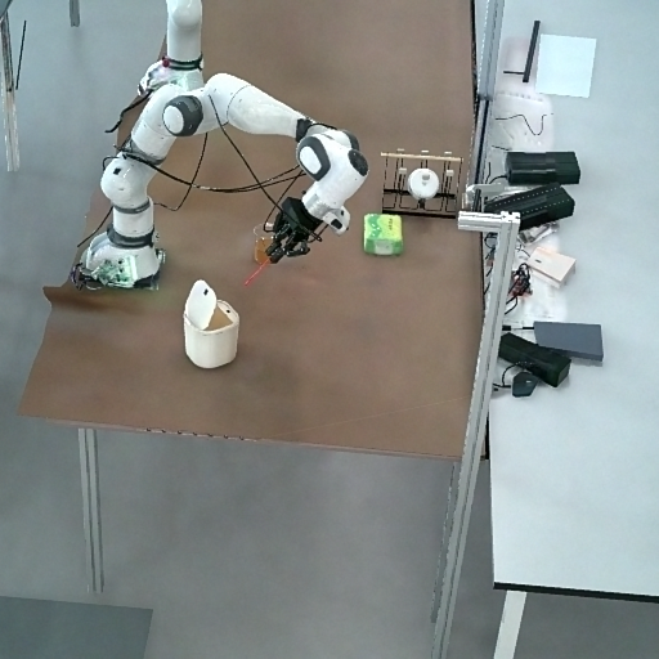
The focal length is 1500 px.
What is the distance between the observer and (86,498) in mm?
4079

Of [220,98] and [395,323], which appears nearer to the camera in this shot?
[220,98]

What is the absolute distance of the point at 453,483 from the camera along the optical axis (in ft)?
12.994

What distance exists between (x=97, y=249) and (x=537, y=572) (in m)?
1.572

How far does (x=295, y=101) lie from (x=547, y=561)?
2.174 m

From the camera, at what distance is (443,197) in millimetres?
4545

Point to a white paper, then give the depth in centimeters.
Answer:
(563, 72), 537.5 centimeters

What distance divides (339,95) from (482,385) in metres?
1.894

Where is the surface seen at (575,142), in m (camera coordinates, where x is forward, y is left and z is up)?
(5.004, -0.823, 0.625)

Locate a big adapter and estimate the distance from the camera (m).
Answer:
(554, 362), 3.996 m

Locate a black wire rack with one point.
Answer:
[403,193]

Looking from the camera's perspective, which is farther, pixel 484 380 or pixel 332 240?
pixel 332 240

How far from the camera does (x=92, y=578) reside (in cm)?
427.7

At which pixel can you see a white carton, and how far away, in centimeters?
(559,267), 438.3 centimeters

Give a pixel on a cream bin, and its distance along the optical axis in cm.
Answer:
(215, 343), 392.0 cm

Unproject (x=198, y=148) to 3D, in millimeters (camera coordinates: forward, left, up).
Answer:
(4833, 421, 583)

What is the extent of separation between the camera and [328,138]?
11.937ft

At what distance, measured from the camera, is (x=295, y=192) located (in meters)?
4.667

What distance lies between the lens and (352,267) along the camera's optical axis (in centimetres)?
437.5

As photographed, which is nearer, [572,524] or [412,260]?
[572,524]

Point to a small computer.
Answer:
(552, 334)

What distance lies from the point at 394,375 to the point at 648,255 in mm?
996

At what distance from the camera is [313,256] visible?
14.448 feet
